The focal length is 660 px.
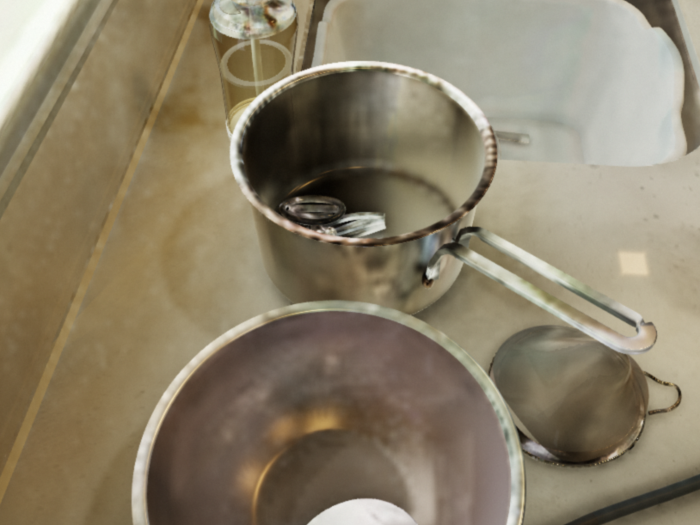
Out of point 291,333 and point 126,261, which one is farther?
point 126,261

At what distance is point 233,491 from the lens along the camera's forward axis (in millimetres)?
391

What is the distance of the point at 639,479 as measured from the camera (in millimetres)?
396

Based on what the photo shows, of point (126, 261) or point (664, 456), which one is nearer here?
point (664, 456)

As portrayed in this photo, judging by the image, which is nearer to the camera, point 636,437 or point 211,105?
point 636,437

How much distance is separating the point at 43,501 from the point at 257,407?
0.140 meters

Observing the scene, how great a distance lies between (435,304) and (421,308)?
1.9cm

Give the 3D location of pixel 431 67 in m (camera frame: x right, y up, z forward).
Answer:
(0.108, 0.257, 0.874)

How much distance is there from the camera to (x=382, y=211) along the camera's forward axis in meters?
0.530

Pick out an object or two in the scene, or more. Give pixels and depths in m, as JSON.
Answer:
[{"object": "metal utensil", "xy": [365, 222], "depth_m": 0.508}, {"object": "steel pot", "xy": [357, 123], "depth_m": 0.523}, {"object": "small metal strainer", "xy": [548, 385], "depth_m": 0.395}]

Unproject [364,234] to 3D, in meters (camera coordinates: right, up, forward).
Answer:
(0.011, 0.022, 0.507)

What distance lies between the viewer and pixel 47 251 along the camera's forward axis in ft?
1.504

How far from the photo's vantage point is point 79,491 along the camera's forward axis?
0.405m

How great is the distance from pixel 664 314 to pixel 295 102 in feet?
1.020

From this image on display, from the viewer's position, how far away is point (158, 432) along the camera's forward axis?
1.129 feet

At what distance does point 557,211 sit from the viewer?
53.3 cm

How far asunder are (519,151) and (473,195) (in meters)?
0.529

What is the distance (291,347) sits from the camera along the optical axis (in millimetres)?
404
